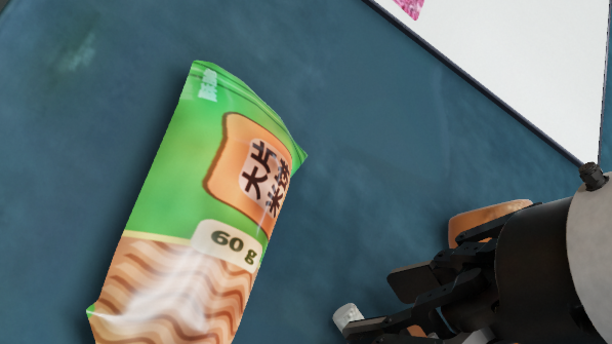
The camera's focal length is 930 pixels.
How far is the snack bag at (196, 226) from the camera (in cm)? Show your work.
Physical size ~ 7.7 cm
Edges: (136, 200), (263, 255)
Apparent size = sqrt((263 - 136)**2 + (255 - 200)**2) = 138 px
Distance from the camera = focal length * physical size / apparent size = 930 * 7.7 / 138 = 51.9 cm
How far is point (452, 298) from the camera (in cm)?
48.6
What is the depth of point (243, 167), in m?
0.530
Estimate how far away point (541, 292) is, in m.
0.431
